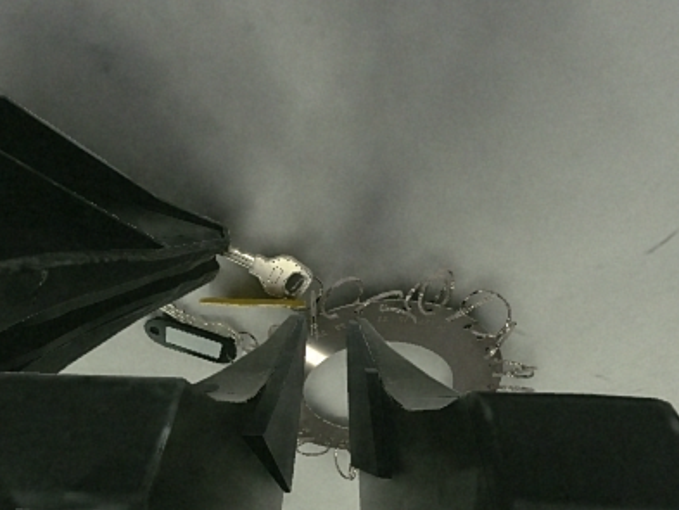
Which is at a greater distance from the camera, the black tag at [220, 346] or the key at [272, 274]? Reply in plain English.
I think the black tag.
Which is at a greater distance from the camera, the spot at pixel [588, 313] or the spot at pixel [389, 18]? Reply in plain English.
I think the spot at pixel [588, 313].
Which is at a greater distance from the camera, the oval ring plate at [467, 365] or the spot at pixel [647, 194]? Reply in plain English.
I think the oval ring plate at [467, 365].
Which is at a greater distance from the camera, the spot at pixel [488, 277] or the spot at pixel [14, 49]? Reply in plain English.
I think the spot at pixel [488, 277].
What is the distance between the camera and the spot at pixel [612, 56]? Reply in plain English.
It's about 134 mm away.
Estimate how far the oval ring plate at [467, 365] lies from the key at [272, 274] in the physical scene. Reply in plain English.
About 117 mm, straight-line.
